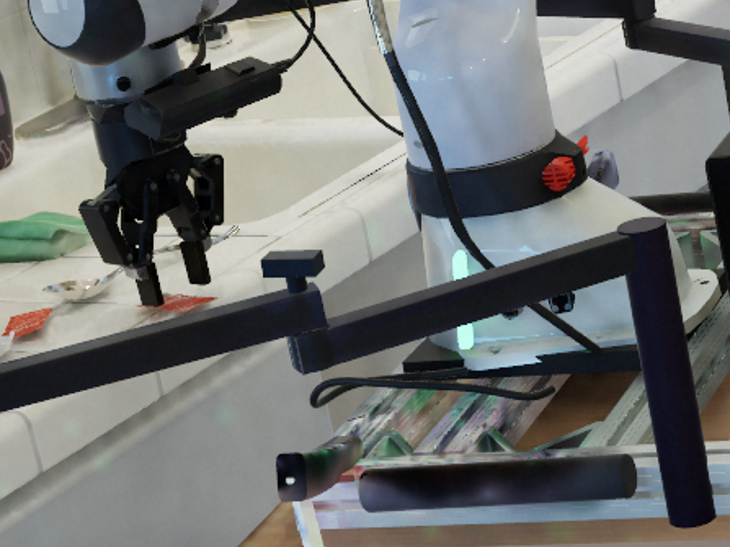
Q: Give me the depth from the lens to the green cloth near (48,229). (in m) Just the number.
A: 2.72
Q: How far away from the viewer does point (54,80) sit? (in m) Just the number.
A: 3.29
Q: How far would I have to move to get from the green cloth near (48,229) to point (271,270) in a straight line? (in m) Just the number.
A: 0.90
